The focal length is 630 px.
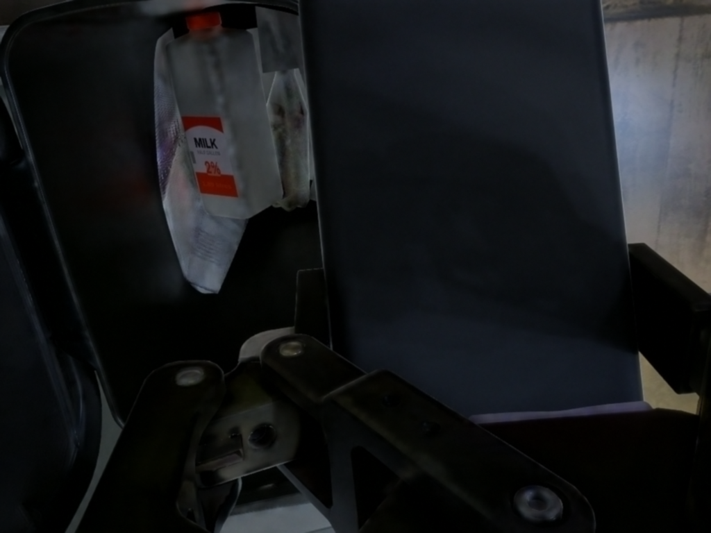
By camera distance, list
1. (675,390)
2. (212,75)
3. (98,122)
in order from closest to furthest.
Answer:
(675,390) < (98,122) < (212,75)

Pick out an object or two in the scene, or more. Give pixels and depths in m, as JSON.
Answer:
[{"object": "milk jug", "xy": [232, 103], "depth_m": 0.747}]

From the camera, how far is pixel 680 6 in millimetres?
1015

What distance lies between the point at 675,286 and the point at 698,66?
1102 millimetres

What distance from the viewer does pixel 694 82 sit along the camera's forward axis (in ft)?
3.492

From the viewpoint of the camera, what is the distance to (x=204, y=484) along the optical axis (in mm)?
115

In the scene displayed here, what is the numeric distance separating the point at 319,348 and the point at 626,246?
0.083m

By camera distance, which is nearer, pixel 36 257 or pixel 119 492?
pixel 119 492

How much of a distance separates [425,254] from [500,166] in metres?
0.028

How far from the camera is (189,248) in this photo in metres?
0.807

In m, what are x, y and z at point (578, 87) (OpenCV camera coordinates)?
(0.054, -0.043, 0.151)

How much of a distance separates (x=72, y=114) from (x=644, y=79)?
917 millimetres

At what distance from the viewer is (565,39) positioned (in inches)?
5.96

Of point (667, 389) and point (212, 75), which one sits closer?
point (212, 75)

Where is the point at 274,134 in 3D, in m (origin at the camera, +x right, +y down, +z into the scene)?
(-0.118, -0.193, 0.919)

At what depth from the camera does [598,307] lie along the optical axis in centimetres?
15.0

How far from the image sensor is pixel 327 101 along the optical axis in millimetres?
148

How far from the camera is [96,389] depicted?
581 millimetres
